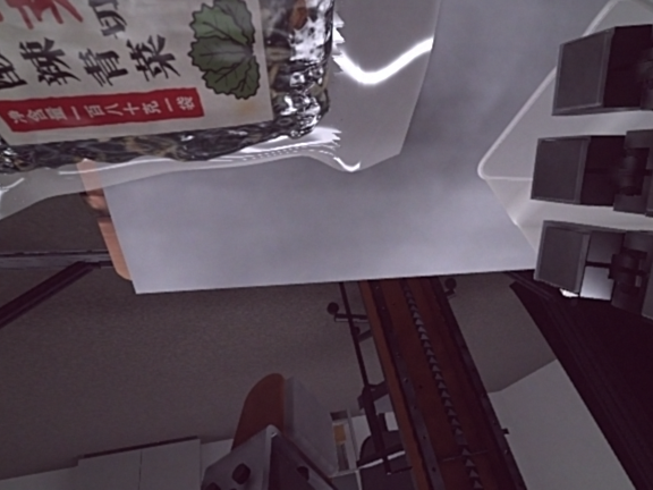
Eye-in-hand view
Is the gap between the camera and the point at 471,238 smaller than 5.8 inches? Nope.
Is the gap between the camera and the point at 627,332 smaller than 100 inches? Yep.
Is the gap between the camera and the point at 68,28 smaller than 10 inches? Yep.
